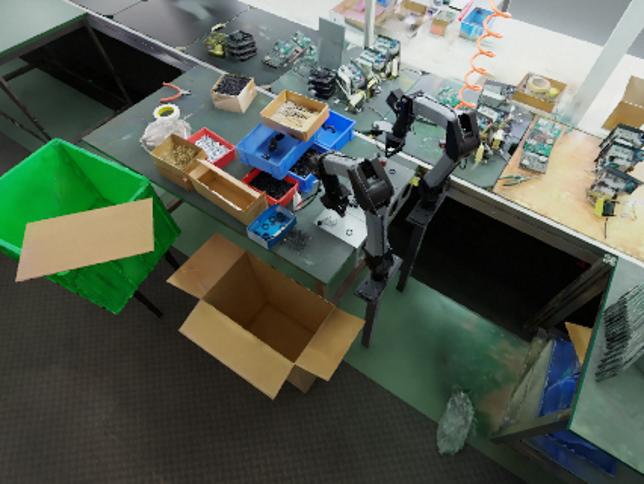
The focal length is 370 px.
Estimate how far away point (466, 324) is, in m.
2.016
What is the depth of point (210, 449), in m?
1.665
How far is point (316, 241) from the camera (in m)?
1.378
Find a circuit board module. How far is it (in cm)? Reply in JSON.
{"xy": [393, 53], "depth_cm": 187.9}
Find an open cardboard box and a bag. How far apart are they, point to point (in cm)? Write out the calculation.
Open cardboard box: pixel (242, 318), depth ≈ 189.4 cm
Bag: pixel (452, 425), depth ≈ 170.9 cm
Offset across the image ≈ 112.9 cm
Depth offset = 189.4 - 170.9 = 18.5 cm
Distance = √(offset across the image² + depth offset²) = √(112.9² + 18.5²) = 114.4 cm
